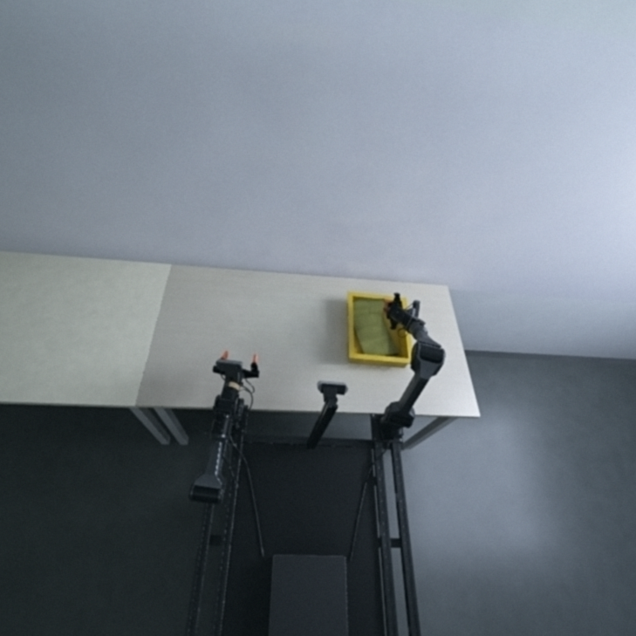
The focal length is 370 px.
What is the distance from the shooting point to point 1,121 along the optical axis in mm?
1172

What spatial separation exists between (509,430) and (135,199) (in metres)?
2.455

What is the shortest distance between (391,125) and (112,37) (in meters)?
0.830

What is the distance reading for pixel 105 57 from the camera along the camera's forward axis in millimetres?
1028

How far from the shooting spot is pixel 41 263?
1656 mm

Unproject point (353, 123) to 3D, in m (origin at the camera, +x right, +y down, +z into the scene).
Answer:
(0.116, -0.629, 1.199)

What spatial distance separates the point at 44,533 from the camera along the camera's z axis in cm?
172.6

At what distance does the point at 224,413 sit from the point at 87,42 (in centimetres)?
110.9

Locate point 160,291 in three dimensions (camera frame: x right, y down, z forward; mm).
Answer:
(-717, -118, 1665)

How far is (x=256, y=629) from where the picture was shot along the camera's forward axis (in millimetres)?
1090

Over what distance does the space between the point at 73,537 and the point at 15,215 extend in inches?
59.03

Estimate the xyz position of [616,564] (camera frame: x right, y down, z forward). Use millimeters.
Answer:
(1646, 1364, 2011)

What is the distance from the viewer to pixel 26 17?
949 mm

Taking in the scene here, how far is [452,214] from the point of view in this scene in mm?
1526

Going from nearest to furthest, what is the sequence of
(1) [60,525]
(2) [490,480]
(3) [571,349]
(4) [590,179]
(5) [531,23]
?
(5) [531,23] → (4) [590,179] → (1) [60,525] → (2) [490,480] → (3) [571,349]

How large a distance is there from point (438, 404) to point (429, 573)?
3.264 ft

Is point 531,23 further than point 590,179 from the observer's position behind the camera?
No

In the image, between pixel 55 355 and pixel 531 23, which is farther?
pixel 55 355

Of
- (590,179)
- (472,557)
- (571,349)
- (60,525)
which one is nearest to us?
(590,179)

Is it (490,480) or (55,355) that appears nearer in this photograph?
(55,355)

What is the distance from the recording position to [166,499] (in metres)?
1.874

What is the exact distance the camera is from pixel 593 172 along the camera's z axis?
4.494 ft

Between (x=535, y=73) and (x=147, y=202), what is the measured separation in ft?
4.539
